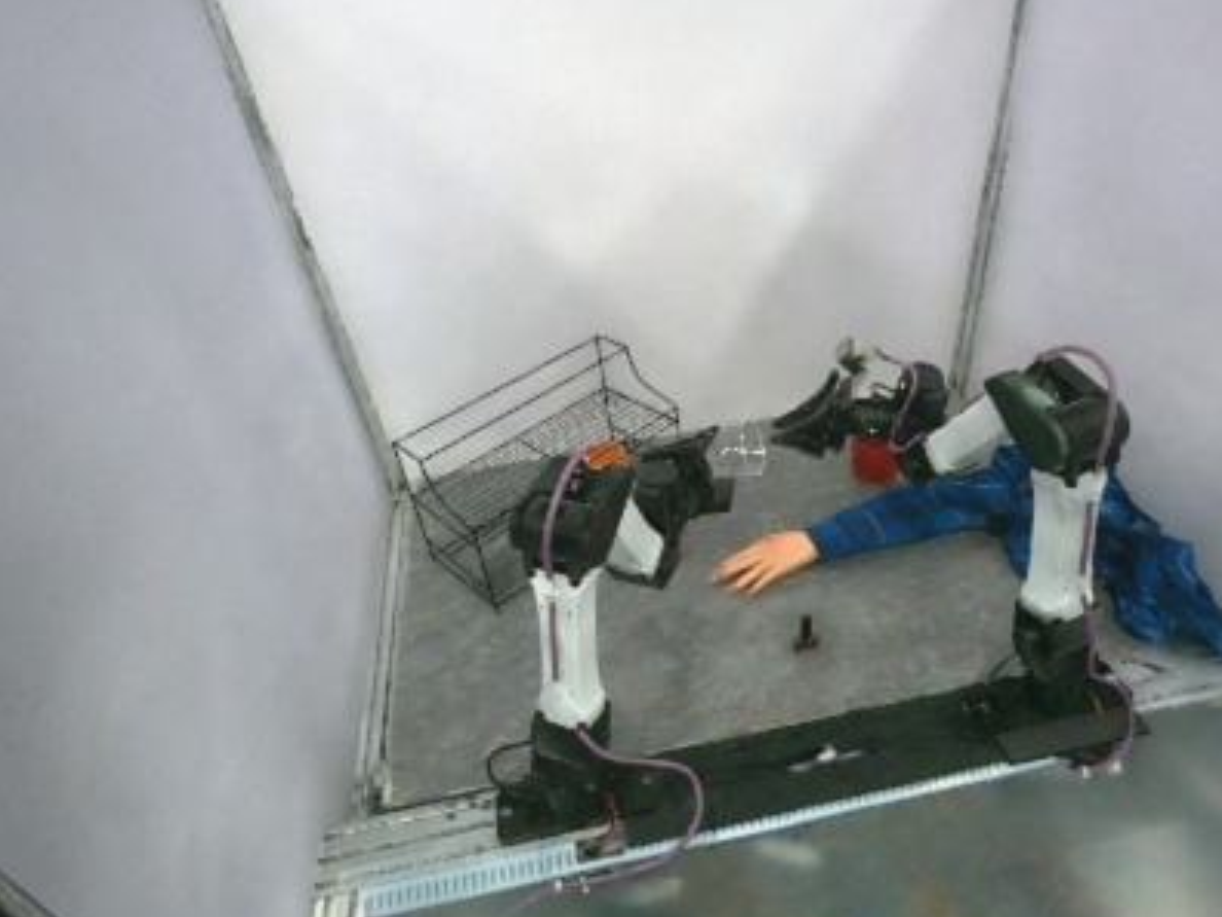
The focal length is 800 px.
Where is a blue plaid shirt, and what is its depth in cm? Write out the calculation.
Pixel: (1164, 612)
Opposite edges: (1114, 623), (1193, 566)
Span in the image = sqrt((1193 - 1114)^2 + (623 - 566)^2) = 97 px
Actual span: about 12.7 cm
Depth = focal length * actual span / span in the image = 800 * 12.7 / 97 = 104.7 cm
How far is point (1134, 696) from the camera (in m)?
1.023
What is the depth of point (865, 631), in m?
1.153
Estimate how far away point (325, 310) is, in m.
1.319
